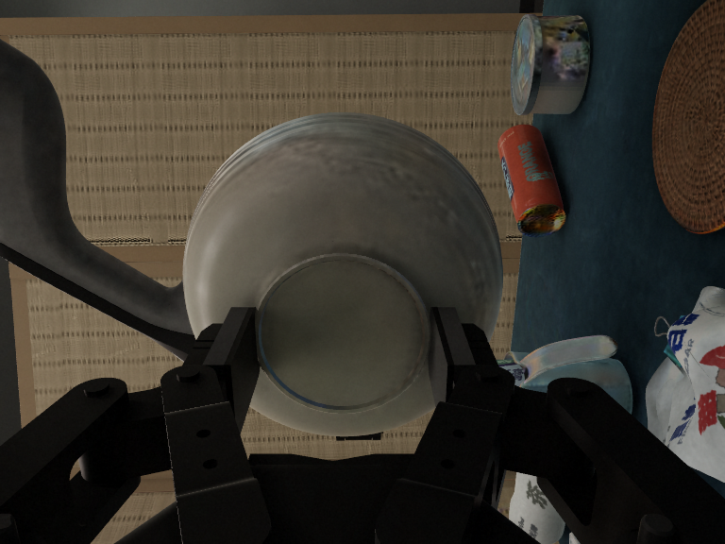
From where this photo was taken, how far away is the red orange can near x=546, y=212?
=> 71.8 centimeters
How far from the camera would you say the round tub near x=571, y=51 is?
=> 64.5 centimeters
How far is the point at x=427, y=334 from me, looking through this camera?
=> 18.0 centimeters
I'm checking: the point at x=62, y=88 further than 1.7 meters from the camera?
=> No
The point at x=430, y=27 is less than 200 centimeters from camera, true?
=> Yes
